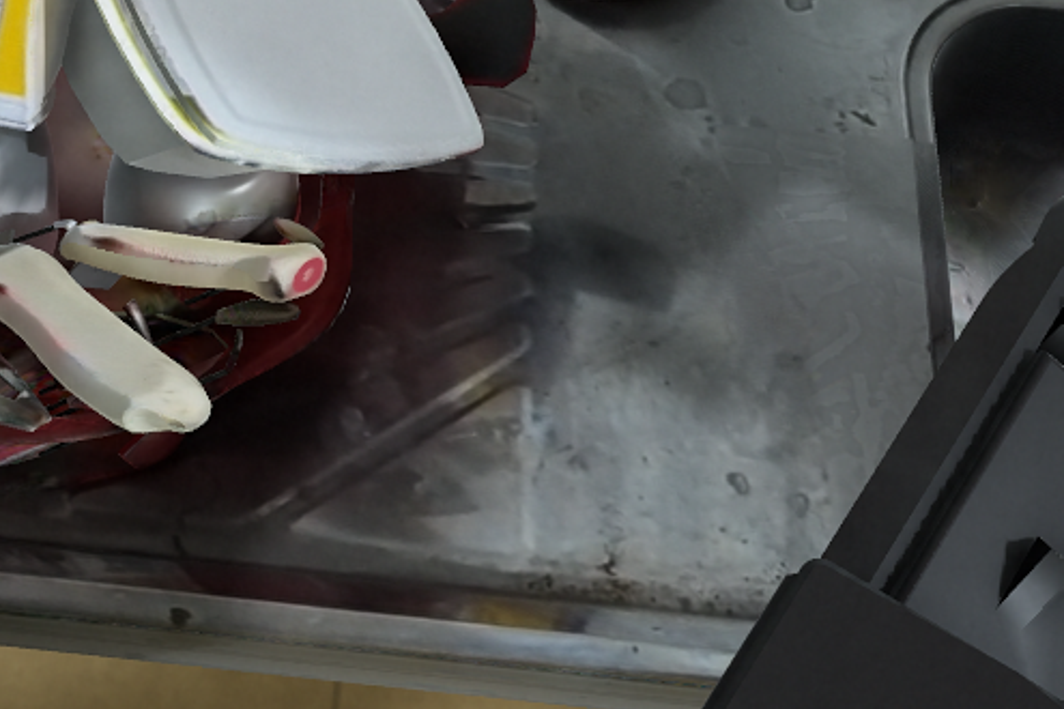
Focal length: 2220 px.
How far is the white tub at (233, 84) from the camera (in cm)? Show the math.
Physical size ≈ 15.4 cm
Edges: (62, 56), (448, 56)
Size in pixels = 448 - 62 = 386 px
Depth = focal length · physical size / size in pixels = 2220 · 15.4 / 386 = 88.6 cm
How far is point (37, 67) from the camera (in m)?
0.855
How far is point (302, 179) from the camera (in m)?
0.945
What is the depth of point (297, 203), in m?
0.924
